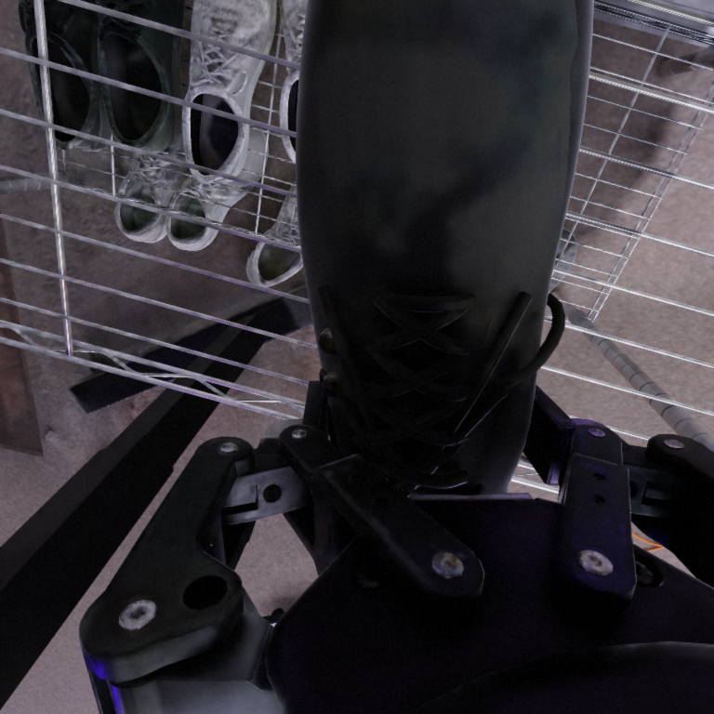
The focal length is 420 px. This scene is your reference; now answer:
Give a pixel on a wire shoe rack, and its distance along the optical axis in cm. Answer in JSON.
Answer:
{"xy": [38, 181], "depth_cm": 61.9}

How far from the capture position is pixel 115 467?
429 mm

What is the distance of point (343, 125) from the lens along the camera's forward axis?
4.29 inches

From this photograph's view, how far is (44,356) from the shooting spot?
1.017 meters

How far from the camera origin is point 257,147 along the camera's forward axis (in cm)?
71.8

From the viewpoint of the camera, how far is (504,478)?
135 millimetres

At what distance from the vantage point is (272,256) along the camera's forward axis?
2.682ft

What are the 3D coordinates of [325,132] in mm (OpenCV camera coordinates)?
(-9, -61, 114)

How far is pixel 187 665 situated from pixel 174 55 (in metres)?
0.713

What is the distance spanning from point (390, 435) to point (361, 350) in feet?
0.083

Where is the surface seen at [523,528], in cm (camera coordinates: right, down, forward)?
(3.5, 3.6, 8.7)

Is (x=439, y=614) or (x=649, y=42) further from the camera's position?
(x=649, y=42)

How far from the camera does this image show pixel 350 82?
0.105 metres

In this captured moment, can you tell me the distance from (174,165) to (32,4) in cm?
25.7

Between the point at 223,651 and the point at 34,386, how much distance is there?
1.277m

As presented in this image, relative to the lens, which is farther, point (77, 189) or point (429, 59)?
point (77, 189)

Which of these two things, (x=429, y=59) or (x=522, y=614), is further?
(x=429, y=59)

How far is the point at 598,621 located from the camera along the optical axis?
0.223 ft
